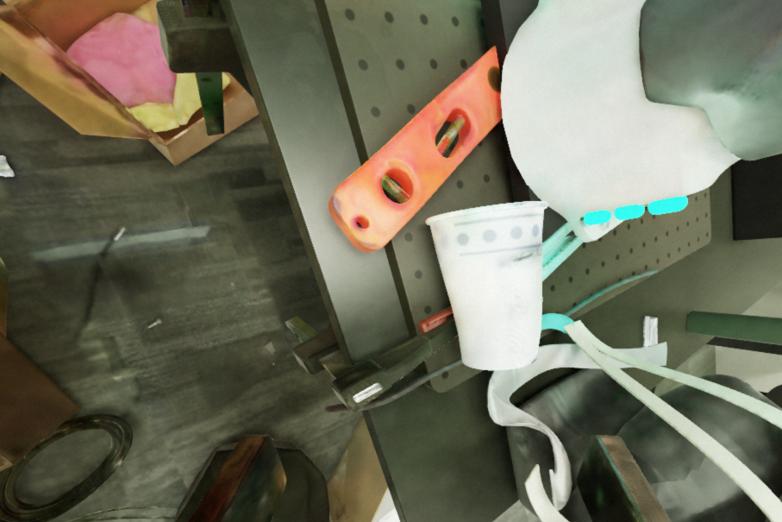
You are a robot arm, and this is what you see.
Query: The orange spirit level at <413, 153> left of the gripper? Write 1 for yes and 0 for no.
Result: 1
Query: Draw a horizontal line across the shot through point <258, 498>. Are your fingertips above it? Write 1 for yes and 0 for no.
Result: 1.
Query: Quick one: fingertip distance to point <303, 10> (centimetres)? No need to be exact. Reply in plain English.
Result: Point <303, 10> lies roughly 24 centimetres from the fingertips.
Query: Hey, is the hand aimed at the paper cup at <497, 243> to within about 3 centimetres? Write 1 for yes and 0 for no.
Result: 0
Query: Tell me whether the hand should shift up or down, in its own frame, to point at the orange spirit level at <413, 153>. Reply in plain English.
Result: In the tool frame, the vertical direction toward the orange spirit level at <413, 153> is up.
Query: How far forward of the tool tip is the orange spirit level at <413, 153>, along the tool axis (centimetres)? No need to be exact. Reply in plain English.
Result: The approach-axis offset between the TCP and the orange spirit level at <413, 153> is 15 centimetres.
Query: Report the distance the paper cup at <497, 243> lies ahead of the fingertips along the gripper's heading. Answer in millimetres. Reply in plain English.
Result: The forward distance from the fingertips along the gripper's axis to the paper cup at <497, 243> is 99 millimetres.
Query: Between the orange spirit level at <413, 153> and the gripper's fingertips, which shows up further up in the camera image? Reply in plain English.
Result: In the camera image, the orange spirit level at <413, 153> appears further up.
